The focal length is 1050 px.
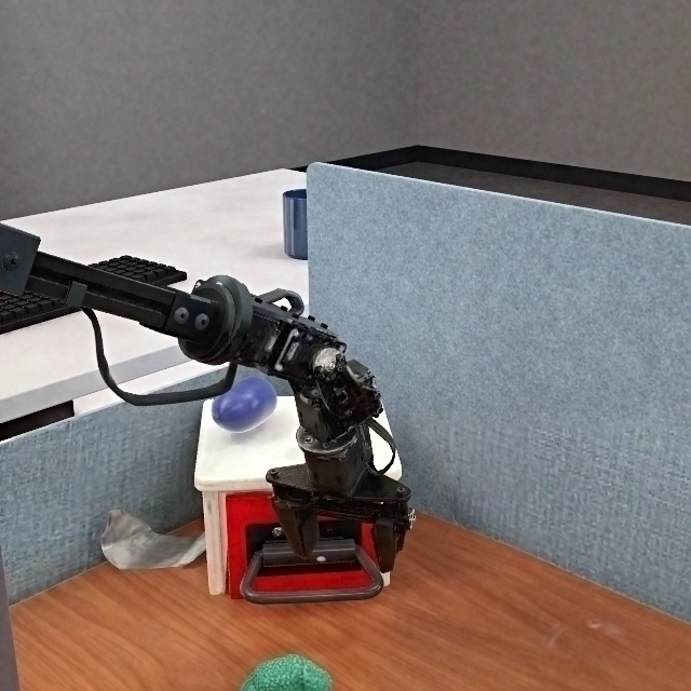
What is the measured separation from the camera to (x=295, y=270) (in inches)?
60.53

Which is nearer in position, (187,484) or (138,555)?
(138,555)

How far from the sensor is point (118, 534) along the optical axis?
0.882 meters

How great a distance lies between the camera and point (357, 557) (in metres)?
0.781

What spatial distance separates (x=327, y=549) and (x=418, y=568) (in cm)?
10.0

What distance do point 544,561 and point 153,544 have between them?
0.325 m

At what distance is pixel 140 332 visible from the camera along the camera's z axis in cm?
128.3

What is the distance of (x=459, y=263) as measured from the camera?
84.4 cm

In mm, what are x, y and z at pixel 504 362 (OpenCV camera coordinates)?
(127, 13, 837)

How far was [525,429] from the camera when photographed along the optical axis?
2.756ft

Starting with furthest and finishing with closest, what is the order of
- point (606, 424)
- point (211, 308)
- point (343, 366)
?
point (606, 424), point (343, 366), point (211, 308)

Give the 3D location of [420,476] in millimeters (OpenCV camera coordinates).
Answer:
(67, 117, 937)

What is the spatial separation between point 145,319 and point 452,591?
0.394 metres

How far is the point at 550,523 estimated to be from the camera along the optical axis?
0.847m

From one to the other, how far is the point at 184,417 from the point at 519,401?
28.8cm

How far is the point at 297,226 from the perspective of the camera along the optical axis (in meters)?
1.569

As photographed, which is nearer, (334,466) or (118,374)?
(334,466)

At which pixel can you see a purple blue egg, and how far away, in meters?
[261, 400], 0.824 meters
